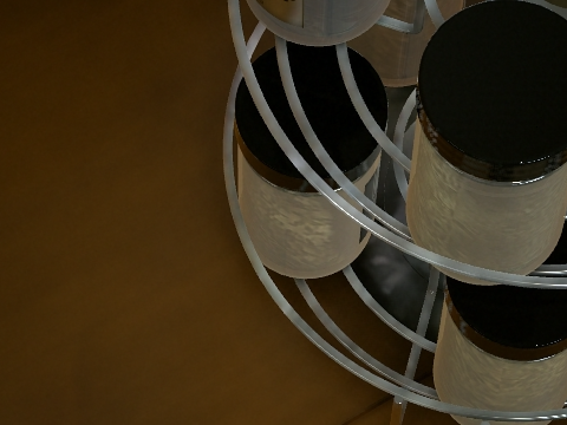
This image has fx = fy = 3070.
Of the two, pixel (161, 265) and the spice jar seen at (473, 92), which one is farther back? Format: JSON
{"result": "pixel (161, 265)"}
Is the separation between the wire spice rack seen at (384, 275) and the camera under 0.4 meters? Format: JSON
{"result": false}
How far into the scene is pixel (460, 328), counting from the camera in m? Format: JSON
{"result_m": 0.883}
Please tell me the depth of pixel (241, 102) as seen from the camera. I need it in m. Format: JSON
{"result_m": 0.897}
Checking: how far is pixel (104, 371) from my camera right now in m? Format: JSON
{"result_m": 0.978}
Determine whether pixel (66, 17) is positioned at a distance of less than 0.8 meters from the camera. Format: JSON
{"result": false}
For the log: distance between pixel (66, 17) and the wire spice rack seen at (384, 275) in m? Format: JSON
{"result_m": 0.140}
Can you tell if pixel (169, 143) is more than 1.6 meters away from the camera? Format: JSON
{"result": false}
